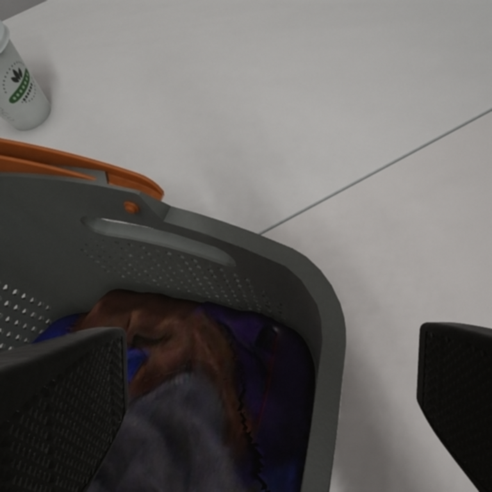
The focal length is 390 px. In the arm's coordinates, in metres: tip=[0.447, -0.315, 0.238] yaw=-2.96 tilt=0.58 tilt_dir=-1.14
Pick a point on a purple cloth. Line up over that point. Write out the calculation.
Purple cloth: pixel (264, 355)
Where the gripper would land: (300, 409)
Offset right in the image ≈ -0.025 m
Offset up in the image ≈ 0.038 m
Image right, in the arm's axes = (cos(yaw), sin(yaw)) = (cos(-2.96), sin(-2.96)) = (-0.984, -0.181)
Image up, in the arm's axes = (-sin(yaw), cos(yaw)) = (0.181, -0.984)
Move = offset right × image right + offset up × image up = -0.025 × (-0.984, -0.181) + 0.038 × (0.181, -0.984) = (0.031, -0.033) m
Target = tip + move = (0.447, -0.315) + (0.031, -0.033) = (0.478, -0.348) m
Length of the move = √(0.031² + (-0.033)²) = 0.045 m
Lined up already (within 0.02 m)? 0.045 ≥ 0.02, so no
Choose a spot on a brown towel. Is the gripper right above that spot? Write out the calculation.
Brown towel: pixel (181, 325)
Where the gripper would land: (300, 409)
Offset right in the image ≈ -0.088 m
Offset up in the image ≈ 0.062 m
Image right, in the arm's axes = (cos(yaw), sin(yaw)) = (cos(-2.96), sin(-2.96)) = (-0.984, -0.181)
Image up, in the arm's axes = (-sin(yaw), cos(yaw)) = (0.181, -0.984)
Move = offset right × image right + offset up × image up = -0.088 × (-0.984, -0.181) + 0.062 × (0.181, -0.984) = (0.098, -0.045) m
Target = tip + move = (0.447, -0.315) + (0.098, -0.045) = (0.545, -0.360) m
Length of the move = √(0.098² + (-0.045)²) = 0.108 m
Lined up (within 0.02 m)? 0.108 ≥ 0.02, so no
